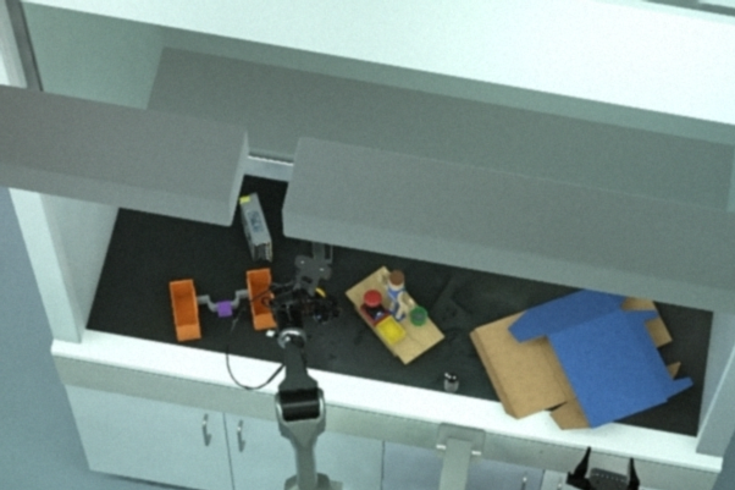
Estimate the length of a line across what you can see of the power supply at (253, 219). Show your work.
True size ≈ 14.5 cm
Opposite edges: (246, 196), (265, 260)
Size in pixels = √((265 − 246)² + (260 − 196)²) = 67 px
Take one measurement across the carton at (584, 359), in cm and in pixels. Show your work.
True size ≈ 40.4 cm
Opposite edges: (497, 392), (666, 330)
Size in pixels = √((666 − 497)² + (392 − 330)²) = 180 px
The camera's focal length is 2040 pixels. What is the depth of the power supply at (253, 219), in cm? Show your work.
Distance from the camera = focal length × true size / size in pixels = 2040 × 14.5 / 67 = 441.5 cm
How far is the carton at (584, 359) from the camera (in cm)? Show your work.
Distance from the camera = focal length × true size / size in pixels = 2040 × 40.4 / 180 = 457.9 cm
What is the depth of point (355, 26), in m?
3.145
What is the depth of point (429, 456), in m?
4.606
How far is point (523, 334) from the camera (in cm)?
443.6
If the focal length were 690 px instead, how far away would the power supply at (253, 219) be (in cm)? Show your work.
Distance from the camera = focal length × true size / size in pixels = 690 × 14.5 / 67 = 149.3 cm
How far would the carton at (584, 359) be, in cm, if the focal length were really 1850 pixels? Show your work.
Distance from the camera = focal length × true size / size in pixels = 1850 × 40.4 / 180 = 415.2 cm
